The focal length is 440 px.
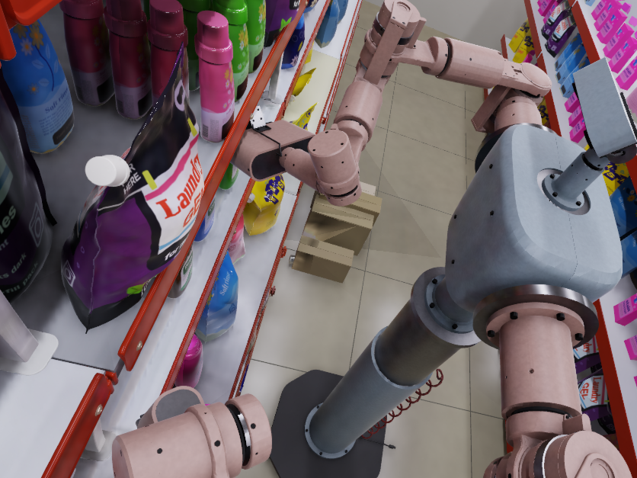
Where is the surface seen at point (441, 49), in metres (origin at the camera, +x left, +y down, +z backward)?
(-0.223, -0.339, -0.780)

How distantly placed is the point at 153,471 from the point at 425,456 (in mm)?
1743

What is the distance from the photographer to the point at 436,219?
260.7 cm

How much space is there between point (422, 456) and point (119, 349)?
66.28 inches

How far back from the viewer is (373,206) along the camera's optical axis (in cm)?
217.4

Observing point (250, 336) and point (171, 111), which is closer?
point (171, 111)

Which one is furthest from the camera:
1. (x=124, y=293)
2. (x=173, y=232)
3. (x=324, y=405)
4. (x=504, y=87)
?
(x=324, y=405)

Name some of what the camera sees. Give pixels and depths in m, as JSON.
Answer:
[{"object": "dark pink softener bottle", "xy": [129, 101], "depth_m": 0.604}, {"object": "black purple pouch", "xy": [148, 230], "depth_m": 0.393}]

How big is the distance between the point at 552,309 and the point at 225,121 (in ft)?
1.62

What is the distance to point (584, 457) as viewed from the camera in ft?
1.32

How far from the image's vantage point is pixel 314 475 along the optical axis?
5.349 ft

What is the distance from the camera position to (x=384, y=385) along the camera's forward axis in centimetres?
109.6

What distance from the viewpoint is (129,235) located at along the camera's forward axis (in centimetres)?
38.5

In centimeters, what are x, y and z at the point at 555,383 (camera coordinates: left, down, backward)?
(-27.8, 17.0, -48.6)

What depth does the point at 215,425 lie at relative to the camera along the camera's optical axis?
344 millimetres

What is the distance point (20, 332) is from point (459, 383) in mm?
1943

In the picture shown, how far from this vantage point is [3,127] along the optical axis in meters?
0.40

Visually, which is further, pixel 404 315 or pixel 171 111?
pixel 404 315
